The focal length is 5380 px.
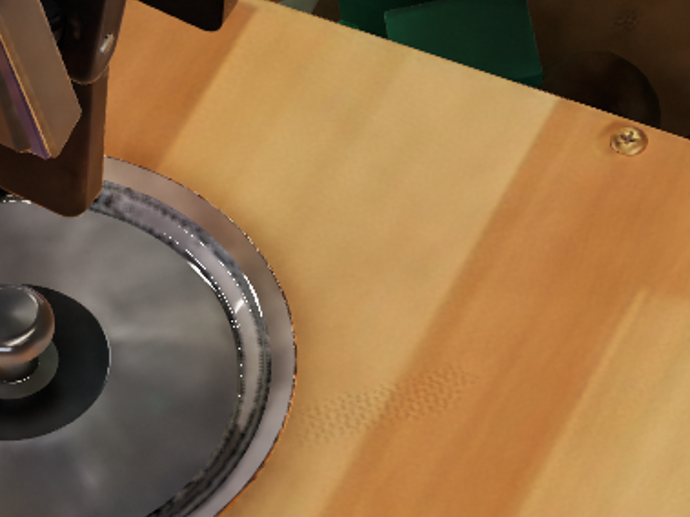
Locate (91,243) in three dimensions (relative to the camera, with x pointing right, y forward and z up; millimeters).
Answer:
(-45, 963, 3)

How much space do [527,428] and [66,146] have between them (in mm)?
132

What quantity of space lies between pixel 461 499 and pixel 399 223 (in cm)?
6.4

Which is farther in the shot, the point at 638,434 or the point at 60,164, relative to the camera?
the point at 638,434

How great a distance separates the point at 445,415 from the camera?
941 mm

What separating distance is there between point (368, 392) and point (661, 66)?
0.20 meters

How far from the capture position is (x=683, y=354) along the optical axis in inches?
37.37

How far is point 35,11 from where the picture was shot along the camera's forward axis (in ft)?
2.52

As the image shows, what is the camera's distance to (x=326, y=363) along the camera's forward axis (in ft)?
3.11

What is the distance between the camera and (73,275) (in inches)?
37.64

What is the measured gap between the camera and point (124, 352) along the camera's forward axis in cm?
94.4

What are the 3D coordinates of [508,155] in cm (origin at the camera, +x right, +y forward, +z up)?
(3.0, 97.9, 1.9)

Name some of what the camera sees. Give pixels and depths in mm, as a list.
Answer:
- metal pot lid (90,452): 931 mm

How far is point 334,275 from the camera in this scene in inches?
37.86

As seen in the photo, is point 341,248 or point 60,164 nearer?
point 60,164

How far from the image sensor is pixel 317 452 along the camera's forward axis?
936mm

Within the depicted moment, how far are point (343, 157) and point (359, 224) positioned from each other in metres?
0.02
